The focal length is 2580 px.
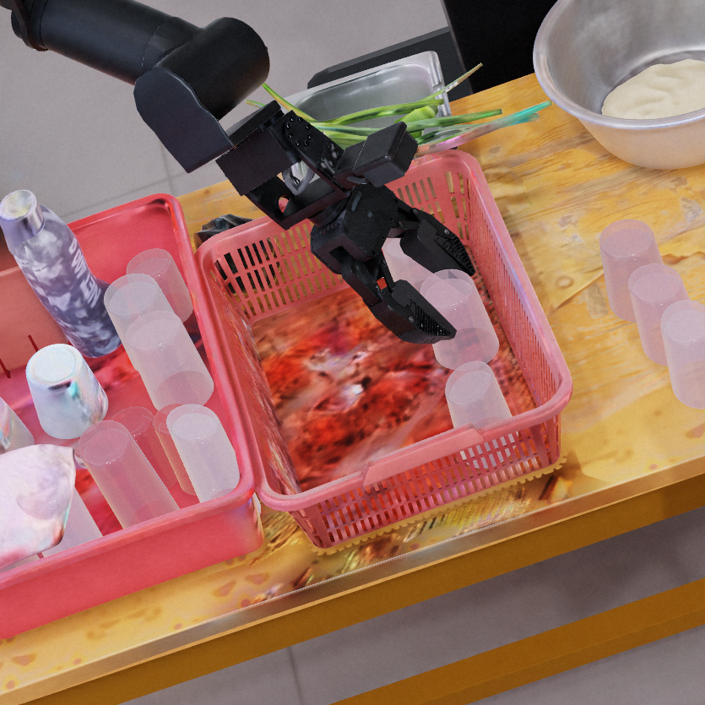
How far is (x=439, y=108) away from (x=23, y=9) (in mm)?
478

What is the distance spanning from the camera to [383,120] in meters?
2.78

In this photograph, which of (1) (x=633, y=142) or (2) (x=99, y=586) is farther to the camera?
(1) (x=633, y=142)

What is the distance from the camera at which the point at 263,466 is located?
2404 mm

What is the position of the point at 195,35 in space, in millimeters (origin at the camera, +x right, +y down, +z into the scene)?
(-145, -292, 2382)

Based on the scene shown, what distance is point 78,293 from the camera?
103.06 inches

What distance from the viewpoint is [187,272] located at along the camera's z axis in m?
2.59

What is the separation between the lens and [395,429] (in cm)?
252.7

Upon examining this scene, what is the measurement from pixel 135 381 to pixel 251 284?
0.15m

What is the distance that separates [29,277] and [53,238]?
0.05m

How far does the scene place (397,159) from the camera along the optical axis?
2338 millimetres

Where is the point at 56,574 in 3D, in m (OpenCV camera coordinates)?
(-0.276, 0.207, 2.414)

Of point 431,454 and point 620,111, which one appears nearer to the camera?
point 431,454

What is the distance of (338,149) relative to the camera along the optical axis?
2.40 metres

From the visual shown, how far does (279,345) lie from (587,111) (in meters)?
0.39

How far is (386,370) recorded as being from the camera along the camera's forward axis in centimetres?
258.4

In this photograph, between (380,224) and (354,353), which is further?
(354,353)
